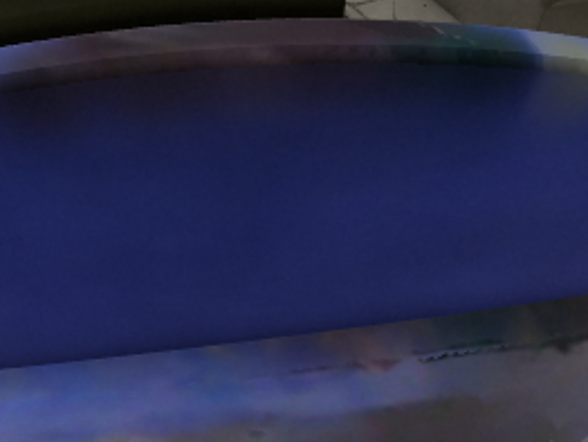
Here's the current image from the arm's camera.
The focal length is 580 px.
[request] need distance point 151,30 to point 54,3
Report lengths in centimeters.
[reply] My estimate is 24.6 centimeters.
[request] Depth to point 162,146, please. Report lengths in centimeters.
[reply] 12.3 centimeters.
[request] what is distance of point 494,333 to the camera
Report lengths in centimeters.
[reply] The depth is 22.1 centimeters.
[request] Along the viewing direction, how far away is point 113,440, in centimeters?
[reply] The depth is 17.9 centimeters.
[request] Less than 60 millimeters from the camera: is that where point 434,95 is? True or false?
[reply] False.
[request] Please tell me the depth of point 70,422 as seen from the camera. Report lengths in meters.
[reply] That's 0.181 meters.
